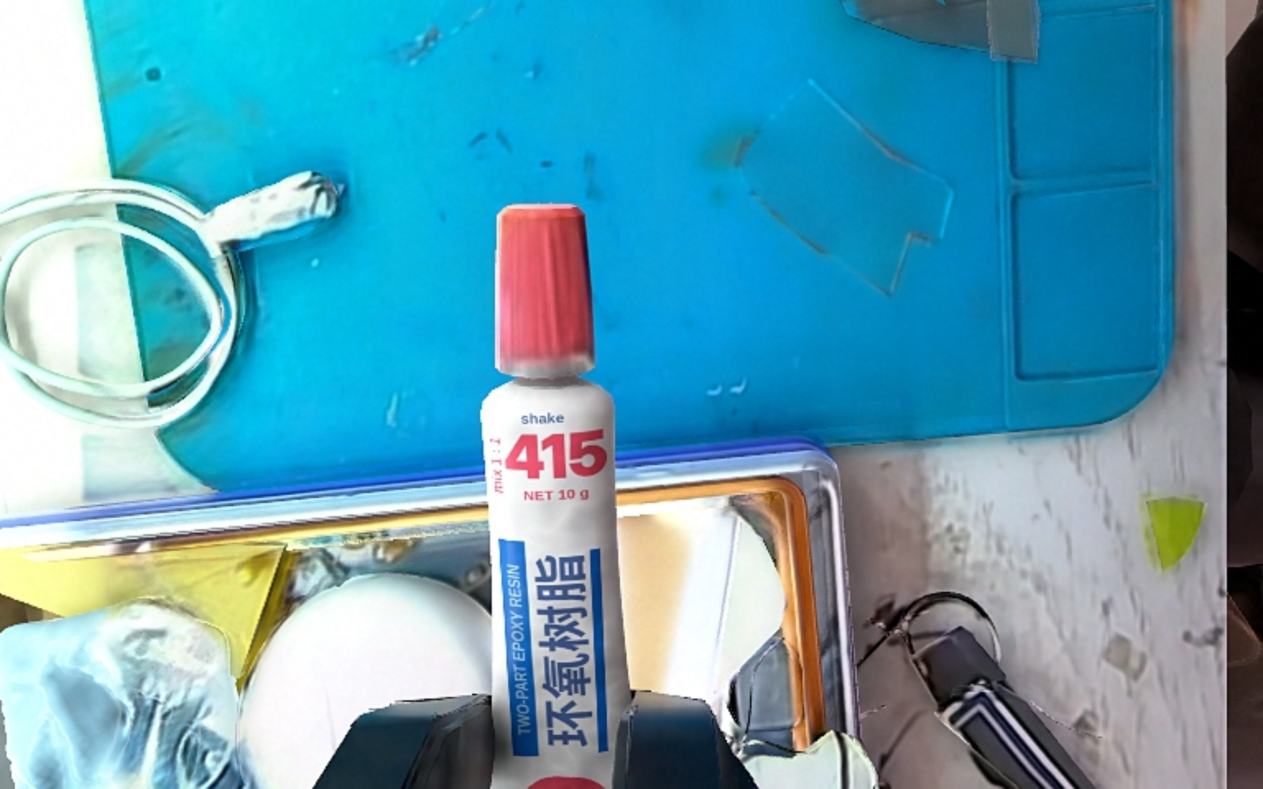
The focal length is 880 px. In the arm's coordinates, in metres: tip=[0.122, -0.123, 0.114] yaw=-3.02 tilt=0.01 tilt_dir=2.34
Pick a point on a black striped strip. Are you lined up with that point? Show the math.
Black striped strip: pixel (985, 715)
Going straight down, the gripper lands at: (587, 551)
Gap right in the picture ~ 0.082 m
Gap up in the picture ~ -0.036 m
Picture right, in the arm's axes = (cos(yaw), sin(yaw)) = (cos(-3.02), sin(-3.02)) = (-0.993, -0.121)
Picture up, in the arm's axes = (-sin(yaw), cos(yaw)) = (0.121, -0.993)
Move = gap right * picture right + gap up * picture up = 0.082 * (-0.993, -0.121) + (-0.036) * (0.121, -0.993) = (-0.086, 0.026) m
New position = tip + move = (0.122, -0.123) + (-0.086, 0.026) = (0.036, -0.097) m
Distance to move = sqrt((-0.086)**2 + 0.026**2) = 0.090 m
Lined up (within 0.02 m)? 0.090 >= 0.02, so no
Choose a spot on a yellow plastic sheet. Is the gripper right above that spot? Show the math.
Yellow plastic sheet: pixel (234, 607)
Going straight down, the gripper lands at: (587, 551)
Gap right in the picture ~ -0.066 m
Gap up in the picture ~ -0.009 m
Picture right, in the arm's axes = (cos(yaw), sin(yaw)) = (cos(-3.02), sin(-3.02)) = (-0.993, -0.121)
Picture up, in the arm's axes = (-sin(yaw), cos(yaw)) = (0.121, -0.993)
Move = gap right * picture right + gap up * picture up = -0.066 * (-0.993, -0.121) + (-0.009) * (0.121, -0.993) = (0.064, 0.017) m
New position = tip + move = (0.122, -0.123) + (0.064, 0.017) = (0.186, -0.106) m
Distance to move = sqrt(0.064**2 + 0.017**2) = 0.066 m
Lined up (within 0.02 m)? 0.066 >= 0.02, so no
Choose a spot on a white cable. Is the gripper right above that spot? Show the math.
White cable: pixel (306, 211)
Going straight down, the gripper lands at: (587, 551)
Gap right in the picture ~ -0.051 m
Gap up in the picture ~ 0.065 m
Picture right, in the arm's axes = (cos(yaw), sin(yaw)) = (cos(-3.02), sin(-3.02)) = (-0.993, -0.121)
Picture up, in the arm's axes = (-sin(yaw), cos(yaw)) = (0.121, -0.993)
Move = gap right * picture right + gap up * picture up = -0.051 * (-0.993, -0.121) + 0.065 * (0.121, -0.993) = (0.059, -0.058) m
New position = tip + move = (0.122, -0.123) + (0.059, -0.058) = (0.181, -0.181) m
Distance to move = sqrt(0.059**2 + (-0.058)**2) = 0.083 m
Lined up (within 0.02 m)? 0.083 >= 0.02, so no
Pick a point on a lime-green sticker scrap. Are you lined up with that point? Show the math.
Lime-green sticker scrap: pixel (1186, 513)
Going straight down, the gripper lands at: (587, 551)
Gap right in the picture ~ 0.121 m
Gap up in the picture ~ 0.005 m
Picture right, in the arm's axes = (cos(yaw), sin(yaw)) = (cos(-3.02), sin(-3.02)) = (-0.993, -0.121)
Picture up, in the arm's axes = (-sin(yaw), cos(yaw)) = (0.121, -0.993)
Move = gap right * picture right + gap up * picture up = 0.121 * (-0.993, -0.121) + 0.005 * (0.121, -0.993) = (-0.120, -0.020) m
New position = tip + move = (0.122, -0.123) + (-0.120, -0.020) = (0.002, -0.143) m
Distance to move = sqrt((-0.120)**2 + (-0.020)**2) = 0.122 m
Lined up (within 0.02 m)? 0.122 >= 0.02, so no
